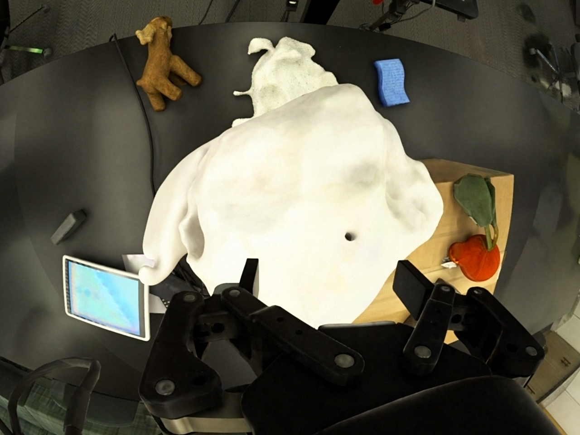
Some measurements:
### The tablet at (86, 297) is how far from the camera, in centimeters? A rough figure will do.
Somewhere near 55 centimeters.

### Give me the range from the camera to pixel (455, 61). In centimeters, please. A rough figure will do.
I'd say 53 centimeters.

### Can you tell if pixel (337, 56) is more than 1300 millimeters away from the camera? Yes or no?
no

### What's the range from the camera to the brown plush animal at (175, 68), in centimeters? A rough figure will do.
The depth is 45 centimeters.

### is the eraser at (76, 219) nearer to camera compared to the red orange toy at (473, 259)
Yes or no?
no

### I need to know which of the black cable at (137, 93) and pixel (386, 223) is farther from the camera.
The black cable at (137, 93) is farther.

